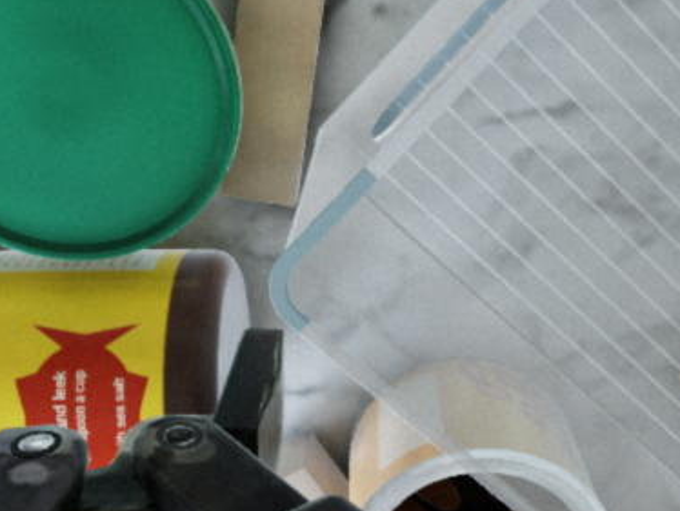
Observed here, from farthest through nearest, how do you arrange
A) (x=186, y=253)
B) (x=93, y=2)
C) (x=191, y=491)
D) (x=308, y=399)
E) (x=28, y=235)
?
(x=308, y=399) → (x=186, y=253) → (x=28, y=235) → (x=93, y=2) → (x=191, y=491)

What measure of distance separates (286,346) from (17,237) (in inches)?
4.46

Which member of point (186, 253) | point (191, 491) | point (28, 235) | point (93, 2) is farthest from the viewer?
point (186, 253)

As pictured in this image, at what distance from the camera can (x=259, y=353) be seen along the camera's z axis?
0.14 metres

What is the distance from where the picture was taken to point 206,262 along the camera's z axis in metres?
0.27

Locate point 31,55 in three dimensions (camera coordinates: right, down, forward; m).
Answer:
(-0.074, -0.048, 0.221)

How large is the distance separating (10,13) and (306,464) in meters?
0.17

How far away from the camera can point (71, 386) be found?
0.798 feet

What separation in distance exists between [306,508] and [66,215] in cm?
16.2

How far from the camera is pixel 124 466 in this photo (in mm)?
117

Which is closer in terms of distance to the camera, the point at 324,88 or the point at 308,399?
the point at 324,88

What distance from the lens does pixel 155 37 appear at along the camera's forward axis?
0.728 ft

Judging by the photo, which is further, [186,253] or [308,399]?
[308,399]

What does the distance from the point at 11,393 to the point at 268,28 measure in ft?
0.41

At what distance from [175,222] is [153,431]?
132 mm

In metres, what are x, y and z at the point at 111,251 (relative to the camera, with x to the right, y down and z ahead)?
(-0.060, -0.001, 0.241)

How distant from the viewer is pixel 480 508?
13.47 inches

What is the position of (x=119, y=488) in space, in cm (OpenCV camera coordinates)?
(-2.7, 2.9, 11.2)

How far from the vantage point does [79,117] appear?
22.8 cm

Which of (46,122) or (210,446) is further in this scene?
(46,122)

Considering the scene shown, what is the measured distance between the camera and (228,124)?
0.754 feet

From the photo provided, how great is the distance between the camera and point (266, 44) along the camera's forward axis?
27.2 cm

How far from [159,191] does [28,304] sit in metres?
0.05
